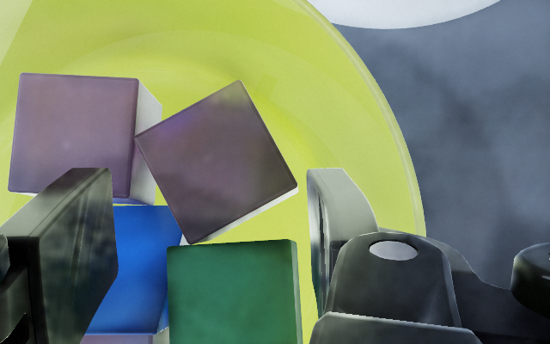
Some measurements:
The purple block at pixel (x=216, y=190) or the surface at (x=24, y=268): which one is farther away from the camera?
the purple block at pixel (x=216, y=190)
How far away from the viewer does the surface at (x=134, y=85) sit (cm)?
12.6 centimeters
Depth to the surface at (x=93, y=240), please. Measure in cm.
10.0 centimeters
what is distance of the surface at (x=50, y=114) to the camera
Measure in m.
0.125 meters
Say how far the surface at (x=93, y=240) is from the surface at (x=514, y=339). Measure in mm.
68 millimeters
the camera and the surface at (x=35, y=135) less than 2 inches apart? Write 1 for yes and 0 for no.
0
